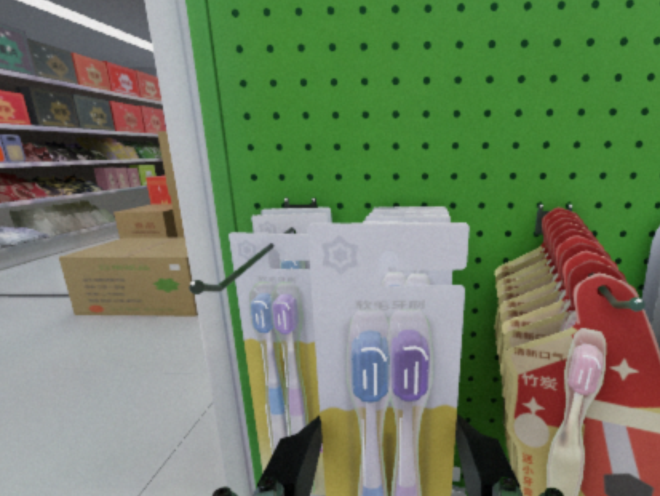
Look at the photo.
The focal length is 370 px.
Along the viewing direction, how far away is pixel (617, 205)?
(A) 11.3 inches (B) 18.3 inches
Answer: A
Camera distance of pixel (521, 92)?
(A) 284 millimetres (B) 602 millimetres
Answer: A
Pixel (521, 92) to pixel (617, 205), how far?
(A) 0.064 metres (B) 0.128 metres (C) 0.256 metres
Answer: B
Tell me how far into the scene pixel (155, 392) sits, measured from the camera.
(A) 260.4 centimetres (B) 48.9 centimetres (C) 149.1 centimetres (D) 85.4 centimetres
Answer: C
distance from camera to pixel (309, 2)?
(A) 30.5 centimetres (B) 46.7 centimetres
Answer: A
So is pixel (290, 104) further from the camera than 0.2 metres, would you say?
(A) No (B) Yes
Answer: B
